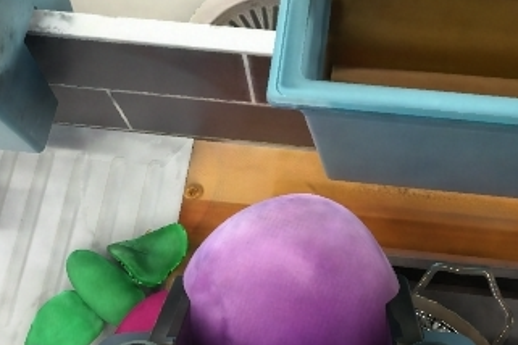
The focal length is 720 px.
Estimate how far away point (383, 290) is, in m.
0.175
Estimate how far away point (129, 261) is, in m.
0.314
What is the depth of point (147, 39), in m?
0.272
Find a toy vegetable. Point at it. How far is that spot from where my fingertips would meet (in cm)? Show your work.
Where the fingertips would meet: pixel (290, 308), depth ≈ 19.8 cm
Toy vegetable: pixel (96, 303), depth ≈ 31.0 cm
Forward = object depth − fingertip depth = 31.0 − 19.8 = 11.2 cm
Right of the fingertips ≈ -8.7 cm
Down from the fingertips ≈ 3.0 cm
Distance = √(forward² + right² + down²) = √(11.2² + (-8.7)² + 3.0²) = 14.5 cm
